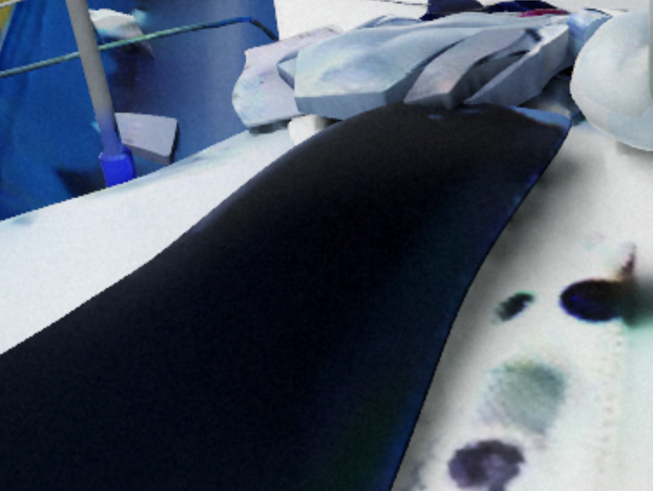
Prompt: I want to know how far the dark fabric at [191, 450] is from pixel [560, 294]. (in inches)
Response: Around 10.5 inches, point to point.

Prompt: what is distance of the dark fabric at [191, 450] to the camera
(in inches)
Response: The dark fabric at [191, 450] sits about 24.7 inches away.

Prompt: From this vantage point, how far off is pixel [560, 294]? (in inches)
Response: Its depth is about 29.7 inches.

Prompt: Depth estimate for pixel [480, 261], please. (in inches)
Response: 27.7 inches.

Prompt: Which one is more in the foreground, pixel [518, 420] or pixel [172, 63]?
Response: The closer one is pixel [518, 420].

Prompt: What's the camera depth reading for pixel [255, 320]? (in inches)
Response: Maybe 26.9 inches.

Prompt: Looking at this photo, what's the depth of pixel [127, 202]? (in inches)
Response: 35.5 inches or so.

